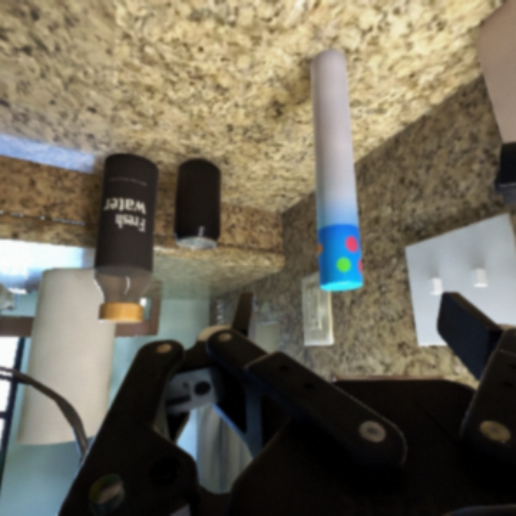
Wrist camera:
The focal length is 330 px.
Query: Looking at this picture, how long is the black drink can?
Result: Looks like 130mm.
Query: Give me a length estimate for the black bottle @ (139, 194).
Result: 200mm, roughly.
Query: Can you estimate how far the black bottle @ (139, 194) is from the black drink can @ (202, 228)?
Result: Best guess: 98mm.
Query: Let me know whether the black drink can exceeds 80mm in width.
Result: no
